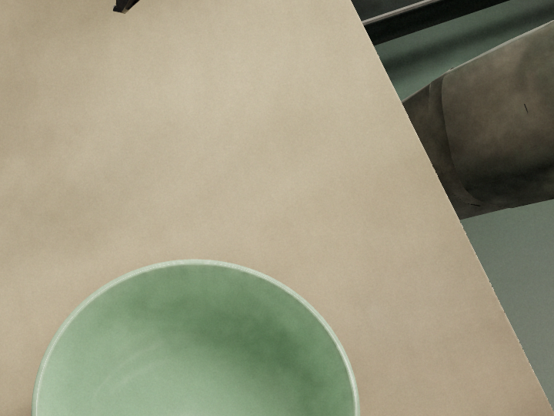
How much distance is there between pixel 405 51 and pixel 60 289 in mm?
975

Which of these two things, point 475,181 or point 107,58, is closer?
point 107,58

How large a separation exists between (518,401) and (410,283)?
0.242 feet

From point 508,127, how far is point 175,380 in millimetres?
333

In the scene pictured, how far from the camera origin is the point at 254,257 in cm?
84.6

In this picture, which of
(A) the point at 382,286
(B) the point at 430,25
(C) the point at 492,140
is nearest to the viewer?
(A) the point at 382,286

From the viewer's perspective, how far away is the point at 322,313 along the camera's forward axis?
837mm

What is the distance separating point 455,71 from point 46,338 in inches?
14.24

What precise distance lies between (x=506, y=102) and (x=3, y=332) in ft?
1.18

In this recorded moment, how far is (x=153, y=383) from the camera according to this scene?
2.602 ft

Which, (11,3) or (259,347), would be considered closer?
(259,347)

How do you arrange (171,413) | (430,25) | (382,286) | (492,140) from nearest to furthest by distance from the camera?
(171,413), (382,286), (492,140), (430,25)

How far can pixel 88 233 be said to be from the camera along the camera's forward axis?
0.85 meters

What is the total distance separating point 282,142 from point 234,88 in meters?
0.04

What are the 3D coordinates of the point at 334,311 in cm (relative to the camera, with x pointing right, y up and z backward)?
(2.6, -4.7, -83.7)

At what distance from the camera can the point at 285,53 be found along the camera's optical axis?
2.917 feet

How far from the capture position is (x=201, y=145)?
2.847 ft

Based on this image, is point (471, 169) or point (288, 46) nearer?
point (288, 46)

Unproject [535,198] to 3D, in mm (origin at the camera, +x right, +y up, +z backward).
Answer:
(154, 6, -1087)

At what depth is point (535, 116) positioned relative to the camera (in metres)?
1.04

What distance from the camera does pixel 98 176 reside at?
859 mm

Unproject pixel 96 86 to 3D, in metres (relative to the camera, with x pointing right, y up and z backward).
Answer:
(-0.087, 0.058, -0.878)

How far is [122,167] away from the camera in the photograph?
86.1 cm
